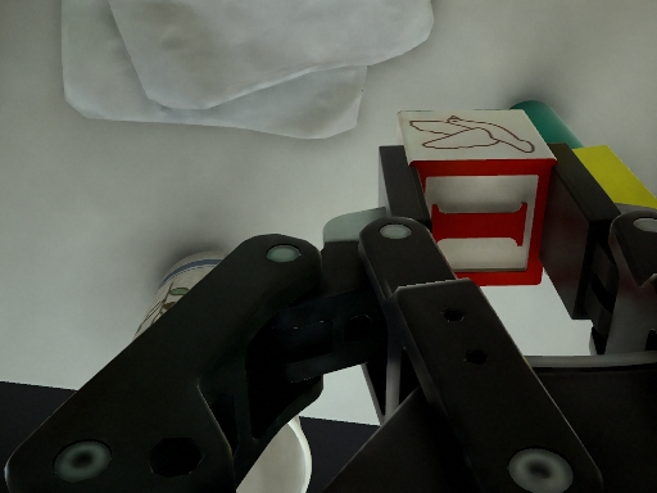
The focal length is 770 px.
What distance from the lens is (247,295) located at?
0.11m

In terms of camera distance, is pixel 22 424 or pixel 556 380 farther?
pixel 22 424

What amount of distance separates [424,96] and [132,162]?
0.440 feet

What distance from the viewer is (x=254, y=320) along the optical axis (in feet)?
0.35

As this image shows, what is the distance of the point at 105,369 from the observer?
0.311 feet

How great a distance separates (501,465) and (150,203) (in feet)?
1.00

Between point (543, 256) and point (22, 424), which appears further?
point (22, 424)

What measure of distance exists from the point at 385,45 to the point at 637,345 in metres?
0.23

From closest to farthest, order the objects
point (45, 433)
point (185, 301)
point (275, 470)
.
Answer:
point (45, 433) → point (185, 301) → point (275, 470)

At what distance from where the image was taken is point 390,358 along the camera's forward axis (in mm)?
109

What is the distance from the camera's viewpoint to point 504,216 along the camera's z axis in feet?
0.52

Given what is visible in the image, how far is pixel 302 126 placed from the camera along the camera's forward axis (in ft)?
1.11

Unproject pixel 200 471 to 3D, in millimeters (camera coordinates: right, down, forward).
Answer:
(-13, 23, 80)

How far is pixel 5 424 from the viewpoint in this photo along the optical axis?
2.444 feet

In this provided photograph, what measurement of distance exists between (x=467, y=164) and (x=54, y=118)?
239 mm

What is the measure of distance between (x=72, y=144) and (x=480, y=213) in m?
0.24

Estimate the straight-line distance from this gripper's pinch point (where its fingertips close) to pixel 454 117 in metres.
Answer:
0.02

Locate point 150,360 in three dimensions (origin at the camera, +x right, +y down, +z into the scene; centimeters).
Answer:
(-2.2, 1.4, 9.6)

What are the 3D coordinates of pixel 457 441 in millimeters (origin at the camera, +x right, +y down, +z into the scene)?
(13, 20, 80)

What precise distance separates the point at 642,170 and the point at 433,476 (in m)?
0.32

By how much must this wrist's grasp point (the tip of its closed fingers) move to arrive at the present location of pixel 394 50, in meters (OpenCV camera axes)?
(-0.003, -0.069, 0.151)

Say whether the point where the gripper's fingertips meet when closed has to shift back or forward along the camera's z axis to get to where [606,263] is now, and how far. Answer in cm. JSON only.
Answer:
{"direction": "back", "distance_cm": 4.1}

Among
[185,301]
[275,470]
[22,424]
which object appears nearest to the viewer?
[185,301]

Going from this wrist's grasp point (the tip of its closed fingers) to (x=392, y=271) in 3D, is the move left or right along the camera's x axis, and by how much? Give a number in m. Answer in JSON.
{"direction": "left", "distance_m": 0.021}

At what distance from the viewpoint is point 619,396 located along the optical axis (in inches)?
3.70

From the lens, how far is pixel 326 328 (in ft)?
0.41

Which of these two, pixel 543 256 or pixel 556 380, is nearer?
pixel 556 380
